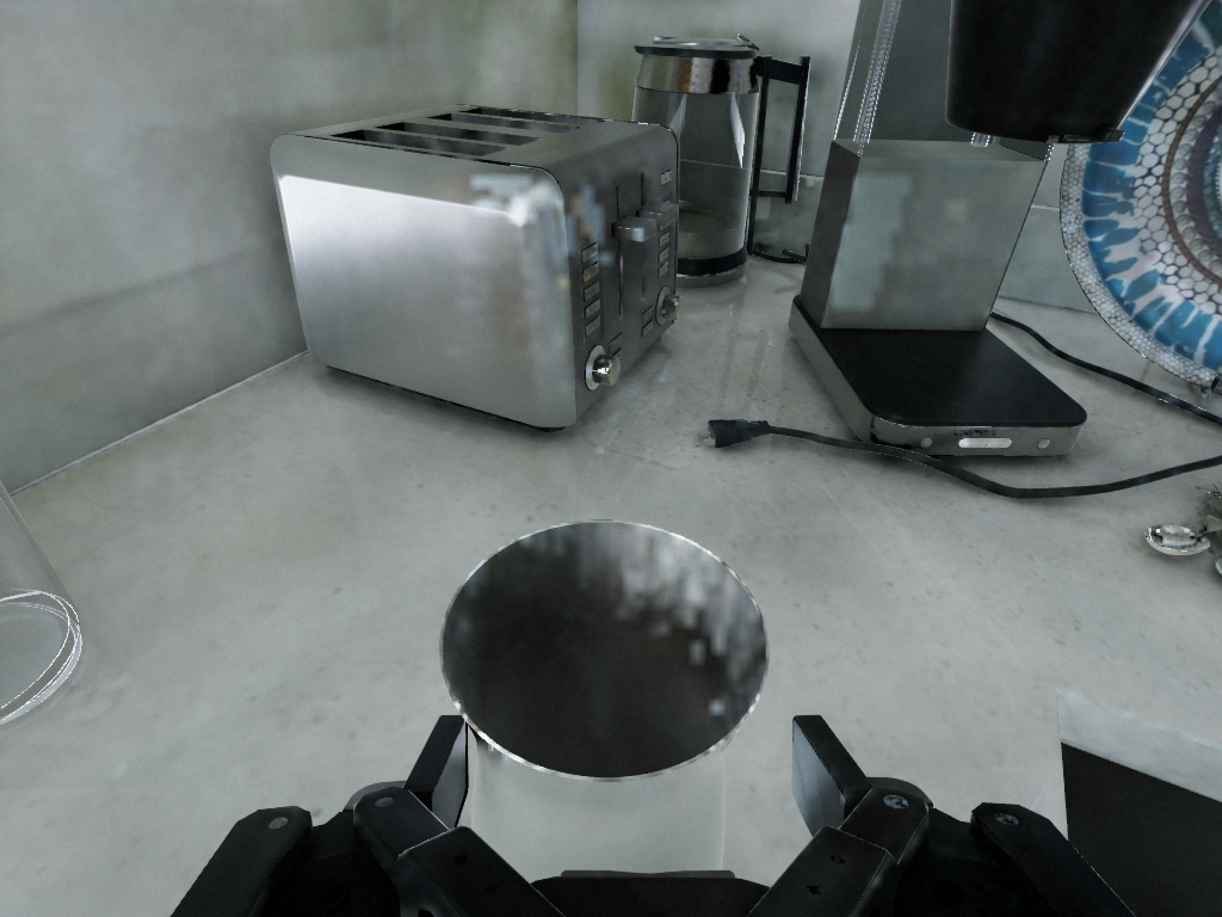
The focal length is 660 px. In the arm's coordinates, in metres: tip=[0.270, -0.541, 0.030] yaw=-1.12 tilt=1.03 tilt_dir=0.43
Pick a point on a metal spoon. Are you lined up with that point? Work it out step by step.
Metal spoon: pixel (1183, 546)
Going straight down, the gripper lands at: (616, 908)
Offset right in the image ≈ 0.377 m
Offset up in the image ≈ 0.216 m
Image right, in the arm's axes = (cos(yaw), sin(yaw)) = (cos(-1.12), sin(-1.12)) = (0.436, -0.900)
Image up, in the arm's axes = (-sin(yaw), cos(yaw)) = (0.900, 0.436)
Move = offset right × image right + offset up × image up = 0.377 × (0.436, -0.900) + 0.216 × (0.900, 0.436) = (0.359, -0.245) m
New position = tip + move = (0.270, -0.541) + (0.359, -0.245) = (0.629, -0.786) m
Length of the move = √(0.359² + (-0.245)²) = 0.435 m
Lined up (within 0.02 m)? 0.435 ≥ 0.02, so no
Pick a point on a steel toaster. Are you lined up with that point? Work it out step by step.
Steel toaster: pixel (430, 228)
Going straight down, the gripper lands at: (616, 908)
Offset right in the image ≈ -0.133 m
Offset up in the image ≈ 0.361 m
Image right, in the arm's axes = (cos(yaw), sin(yaw)) = (cos(-1.12), sin(-1.12)) = (0.436, -0.900)
Image up, in the arm's axes = (-sin(yaw), cos(yaw)) = (0.900, 0.436)
Move = offset right × image right + offset up × image up = -0.133 × (0.436, -0.900) + 0.361 × (0.900, 0.436) = (0.267, 0.277) m
New position = tip + move = (0.270, -0.541) + (0.267, 0.277) = (0.537, -0.264) m
Length of the move = √(0.267² + 0.277²) = 0.385 m
Lined up (within 0.02 m)? 0.385 ≥ 0.02, so no
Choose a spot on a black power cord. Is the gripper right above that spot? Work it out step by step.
Black power cord: pixel (728, 431)
Going straight down, the gripper lands at: (616, 908)
Offset right in the image ≈ 0.090 m
Offset up in the image ≈ 0.330 m
Image right, in the arm's axes = (cos(yaw), sin(yaw)) = (cos(-1.12), sin(-1.12)) = (0.436, -0.900)
Image up, in the arm's axes = (-sin(yaw), cos(yaw)) = (0.900, 0.436)
Move = offset right × image right + offset up × image up = 0.090 × (0.436, -0.900) + 0.330 × (0.900, 0.436) = (0.336, 0.063) m
New position = tip + move = (0.270, -0.541) + (0.336, 0.063) = (0.606, -0.478) m
Length of the move = √(0.336² + 0.063²) = 0.342 m
Lined up (within 0.02 m)? 0.342 ≥ 0.02, so no
